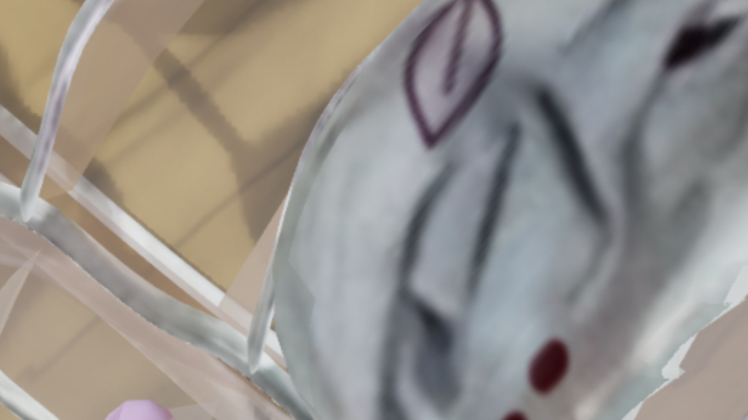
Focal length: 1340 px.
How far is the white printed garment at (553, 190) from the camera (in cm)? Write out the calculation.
Actual size ~ 4.5 cm
Edge pixels: (386, 38), (704, 327)
Apparent size = sqrt((704 - 386)**2 + (327 - 38)**2) = 430 px
Depth = focal length * actual size / apparent size = 1340 * 4.5 / 430 = 14.0 cm
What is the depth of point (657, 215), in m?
0.135
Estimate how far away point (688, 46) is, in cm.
12.8
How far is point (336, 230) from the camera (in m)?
0.139
